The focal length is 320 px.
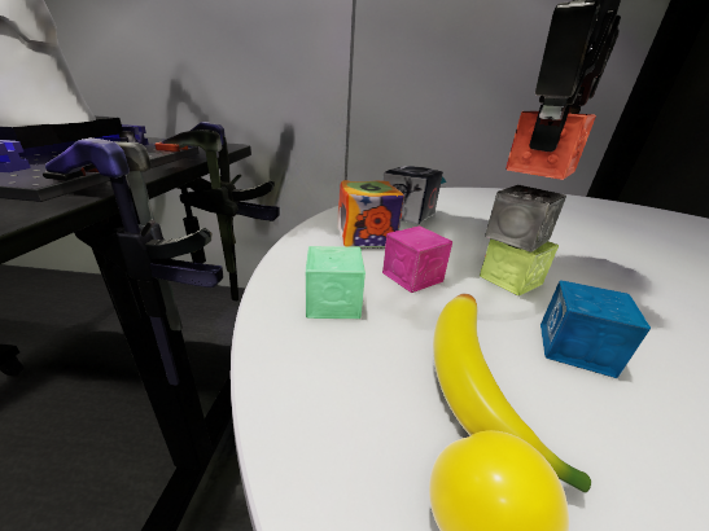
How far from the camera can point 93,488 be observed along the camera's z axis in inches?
31.17

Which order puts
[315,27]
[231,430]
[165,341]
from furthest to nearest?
1. [315,27]
2. [231,430]
3. [165,341]

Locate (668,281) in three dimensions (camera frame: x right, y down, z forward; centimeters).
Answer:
(40.7, 2.3, 43.0)

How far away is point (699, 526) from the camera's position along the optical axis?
0.561 ft

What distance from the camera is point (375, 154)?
52.75 inches

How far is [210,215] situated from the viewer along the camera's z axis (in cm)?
152.0

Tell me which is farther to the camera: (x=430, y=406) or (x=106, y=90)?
(x=106, y=90)

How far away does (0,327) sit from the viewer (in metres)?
1.31

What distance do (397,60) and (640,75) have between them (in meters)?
0.83

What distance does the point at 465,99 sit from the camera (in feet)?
4.03

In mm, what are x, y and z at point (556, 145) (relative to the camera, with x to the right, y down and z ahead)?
(183, -107, 304)

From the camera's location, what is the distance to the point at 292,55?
1211mm

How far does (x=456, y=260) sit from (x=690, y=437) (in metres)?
0.27

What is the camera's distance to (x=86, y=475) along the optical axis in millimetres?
818

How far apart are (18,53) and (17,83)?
0.106ft

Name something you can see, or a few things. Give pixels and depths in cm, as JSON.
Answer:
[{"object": "orange cube", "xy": [568, 152], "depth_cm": 30.3}, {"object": "blue cube", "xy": [582, 321], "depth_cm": 25.8}, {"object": "yellow banana", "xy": [455, 371], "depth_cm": 21.8}, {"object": "green block", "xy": [331, 285], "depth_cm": 29.3}, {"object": "yellow fruit", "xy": [504, 503], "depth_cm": 12.7}, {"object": "gray cube", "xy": [535, 219], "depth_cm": 34.0}]

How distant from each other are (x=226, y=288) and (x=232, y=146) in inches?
46.17

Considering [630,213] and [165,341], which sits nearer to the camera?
[165,341]
